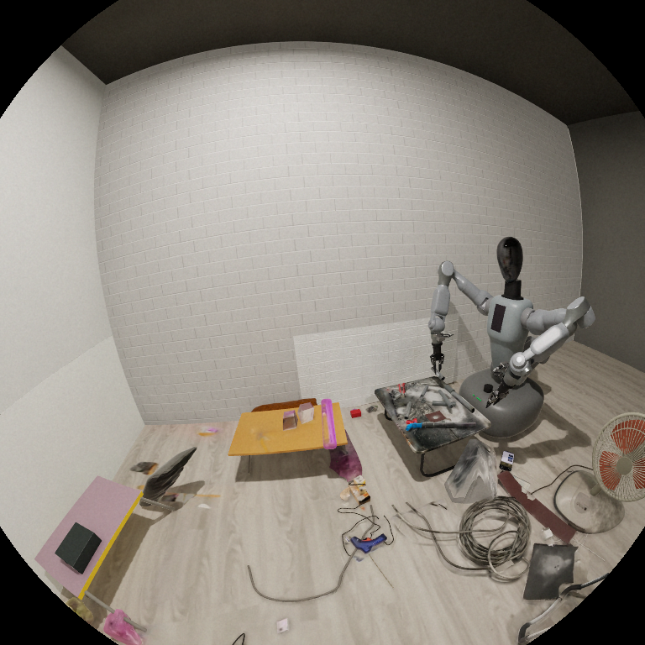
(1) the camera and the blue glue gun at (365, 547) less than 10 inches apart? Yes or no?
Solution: No.
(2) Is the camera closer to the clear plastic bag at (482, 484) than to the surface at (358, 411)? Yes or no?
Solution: Yes.
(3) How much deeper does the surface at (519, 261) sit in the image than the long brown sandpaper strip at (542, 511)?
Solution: 15.6 inches.
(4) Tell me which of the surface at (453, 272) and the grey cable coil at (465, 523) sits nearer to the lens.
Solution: The grey cable coil at (465, 523).
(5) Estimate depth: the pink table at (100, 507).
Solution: 25.0 inches.
